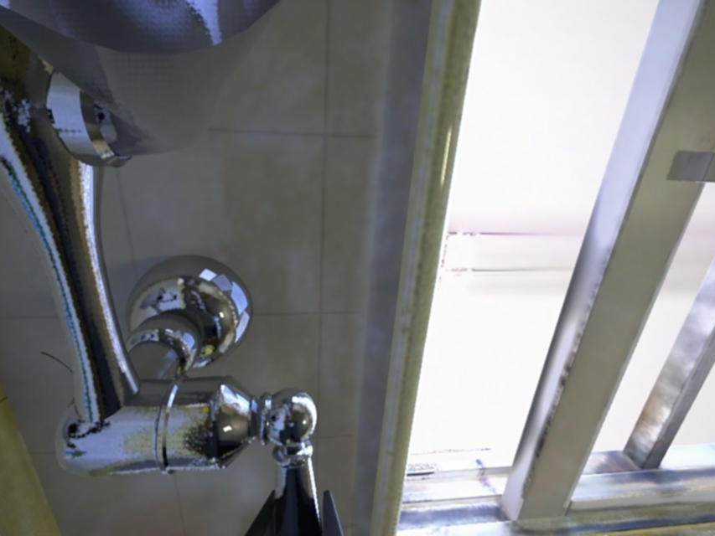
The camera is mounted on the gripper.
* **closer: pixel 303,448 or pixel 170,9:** pixel 170,9
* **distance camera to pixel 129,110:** 2.6 cm
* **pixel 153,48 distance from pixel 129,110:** 4.1 cm
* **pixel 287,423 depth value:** 11.2 cm
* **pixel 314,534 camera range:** 12.4 cm
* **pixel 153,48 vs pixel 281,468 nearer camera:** pixel 153,48
